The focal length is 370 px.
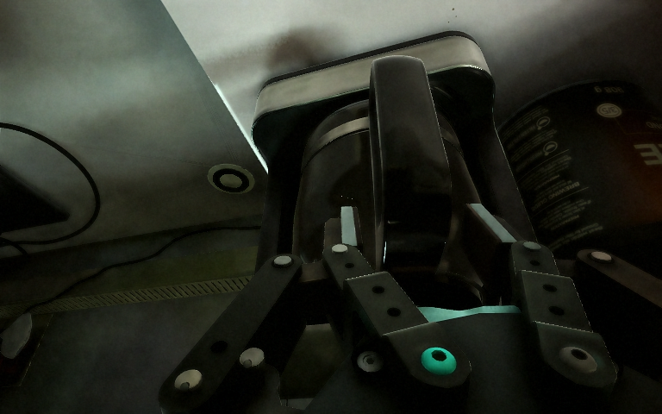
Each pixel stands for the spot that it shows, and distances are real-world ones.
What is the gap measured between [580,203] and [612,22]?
0.15 meters

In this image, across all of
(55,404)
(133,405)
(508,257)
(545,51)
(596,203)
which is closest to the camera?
(508,257)

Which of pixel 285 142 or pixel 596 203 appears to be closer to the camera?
pixel 596 203

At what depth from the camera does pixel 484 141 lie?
0.30 m

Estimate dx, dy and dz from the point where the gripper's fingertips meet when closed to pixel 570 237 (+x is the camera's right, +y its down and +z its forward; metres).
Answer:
(0.143, 0.016, 0.109)

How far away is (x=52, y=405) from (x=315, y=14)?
76.6 cm

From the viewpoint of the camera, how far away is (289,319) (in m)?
0.12

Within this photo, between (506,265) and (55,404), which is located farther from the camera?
(55,404)

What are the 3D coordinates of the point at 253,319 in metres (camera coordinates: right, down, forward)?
(-0.019, 0.028, 0.094)

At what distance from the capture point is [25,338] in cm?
67.3

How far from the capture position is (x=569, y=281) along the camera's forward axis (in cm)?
9.6

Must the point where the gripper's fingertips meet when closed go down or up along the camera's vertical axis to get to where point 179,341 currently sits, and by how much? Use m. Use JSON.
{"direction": "down", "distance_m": 0.226}

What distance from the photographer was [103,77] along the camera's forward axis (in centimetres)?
48.5

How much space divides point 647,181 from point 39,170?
0.80 meters

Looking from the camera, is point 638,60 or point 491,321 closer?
point 491,321

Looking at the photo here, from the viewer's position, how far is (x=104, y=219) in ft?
2.44

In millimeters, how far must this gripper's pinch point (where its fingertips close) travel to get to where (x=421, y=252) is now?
30

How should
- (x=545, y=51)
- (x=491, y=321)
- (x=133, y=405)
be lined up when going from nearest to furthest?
(x=491, y=321), (x=545, y=51), (x=133, y=405)

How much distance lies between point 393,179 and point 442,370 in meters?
0.11

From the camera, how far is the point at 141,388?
0.62 m

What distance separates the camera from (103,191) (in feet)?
2.21

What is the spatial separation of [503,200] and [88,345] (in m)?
0.77

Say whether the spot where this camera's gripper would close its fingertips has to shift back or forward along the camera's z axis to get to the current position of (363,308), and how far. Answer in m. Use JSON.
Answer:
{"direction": "back", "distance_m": 0.082}

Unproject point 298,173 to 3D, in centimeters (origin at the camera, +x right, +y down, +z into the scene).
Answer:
(-3.2, -3.2, 36.7)

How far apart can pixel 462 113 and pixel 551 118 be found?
0.09 meters

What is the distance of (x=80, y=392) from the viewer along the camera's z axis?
2.115 ft

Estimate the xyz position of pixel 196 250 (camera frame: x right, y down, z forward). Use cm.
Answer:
(-27.3, 8.9, 76.3)
